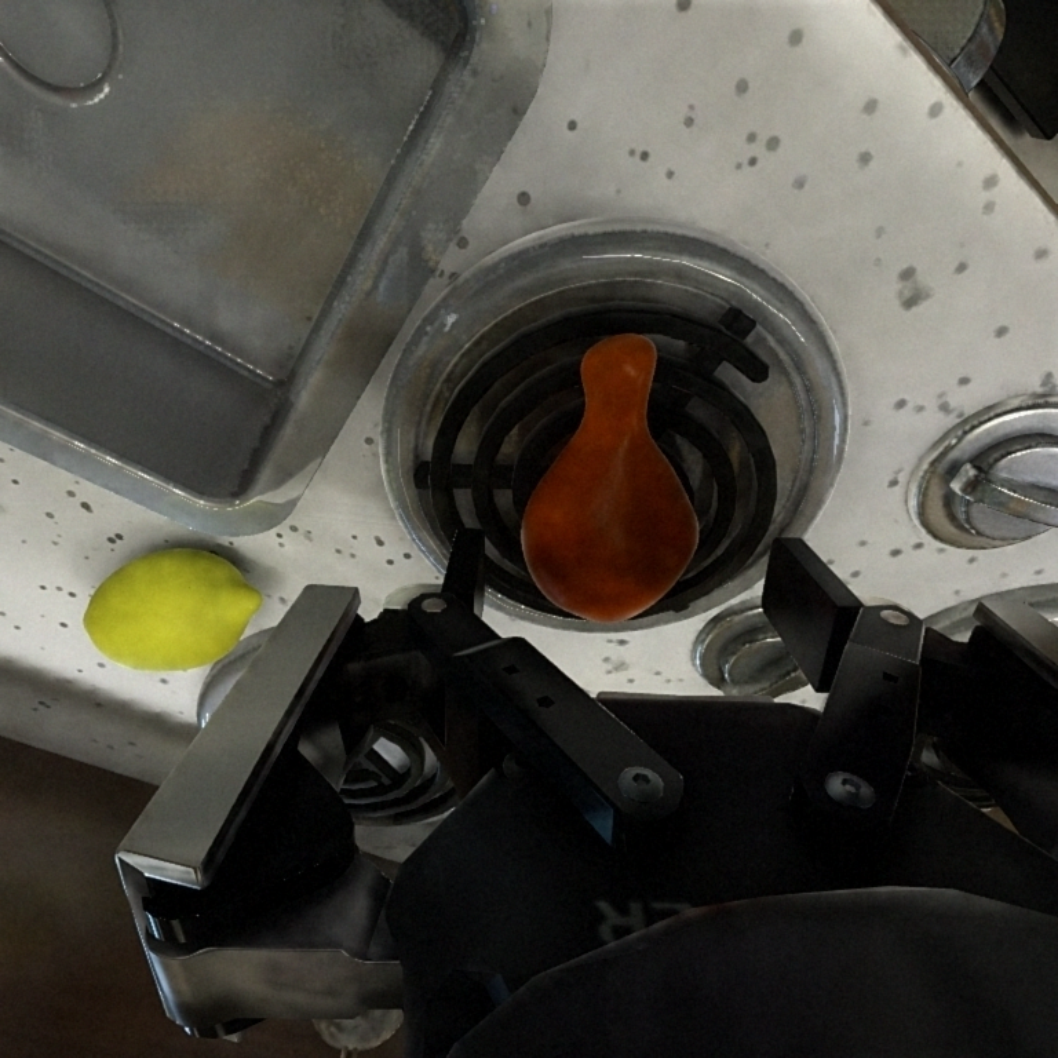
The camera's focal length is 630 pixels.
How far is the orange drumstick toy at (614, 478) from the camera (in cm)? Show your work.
True size ≈ 3.6 cm
Endpoints: (529, 499), (670, 465)
Size in pixels = √((670 − 529)² + (499 − 465)²) = 145 px
Distance from the camera = focal length × true size / size in pixels = 630 × 3.6 / 145 = 15.6 cm
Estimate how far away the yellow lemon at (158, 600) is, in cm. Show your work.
True size ≈ 4.0 cm
Endpoints: (124, 566), (217, 659)
Size in pixels = √((217 − 124)² + (659 − 566)²) = 132 px
Distance from the camera = focal length × true size / size in pixels = 630 × 4.0 / 132 = 19.1 cm
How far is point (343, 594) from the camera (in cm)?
11.4
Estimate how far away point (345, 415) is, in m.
0.183
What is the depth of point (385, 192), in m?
0.207
